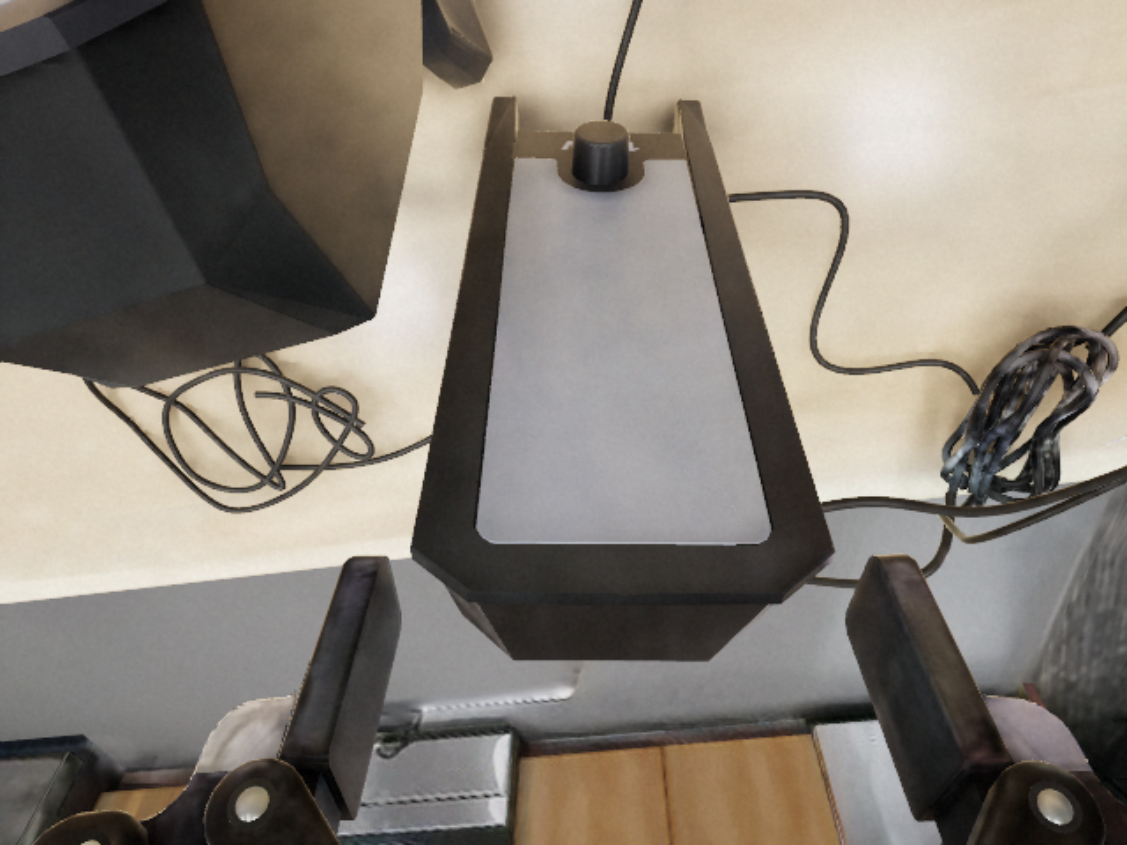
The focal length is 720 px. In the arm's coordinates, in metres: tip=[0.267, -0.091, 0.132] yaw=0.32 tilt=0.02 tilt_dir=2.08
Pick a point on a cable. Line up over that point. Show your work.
Cable: pixel (349, 419)
Where the gripper would land: (602, 302)
Error right in the picture ≈ -0.094 m
Error up in the picture ≈ -0.071 m
Picture right, in the arm's axes = (cos(yaw), sin(yaw)) = (cos(0.32), sin(0.32)) = (0.949, 0.315)
Picture up, in the arm's axes = (-sin(yaw), cos(yaw)) = (-0.315, 0.949)
Move = error right × picture right + error up × picture up = -0.094 × (0.949, 0.315) + (-0.071) × (-0.315, 0.949) = (-0.067, -0.097) m
Goal = tip + move = (0.267, -0.091) + (-0.067, -0.097) = (0.200, -0.188) m
Length of the move = √((-0.067)² + (-0.097)²) = 0.118 m
Lined up before moving (within 0.02 m)? 0.118 ≥ 0.02, so no
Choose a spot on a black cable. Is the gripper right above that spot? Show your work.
Black cable: pixel (751, 194)
Where the gripper would land: (602, 302)
Error right in the picture ≈ 0.050 m
Error up in the picture ≈ 0.015 m
Picture right, in the arm's axes = (cos(yaw), sin(yaw)) = (cos(0.32), sin(0.32)) = (0.949, 0.315)
Picture up, in the arm's axes = (-sin(yaw), cos(yaw)) = (-0.315, 0.949)
Move = error right × picture right + error up × picture up = 0.050 × (0.949, 0.315) + 0.015 × (-0.315, 0.949) = (0.043, 0.030) m
Goal = tip + move = (0.267, -0.091) + (0.043, 0.030) = (0.310, -0.061) m
Length of the move = √(0.043² + 0.030²) = 0.052 m
Lined up (within 0.02 m)? 0.052 ≥ 0.02, so no
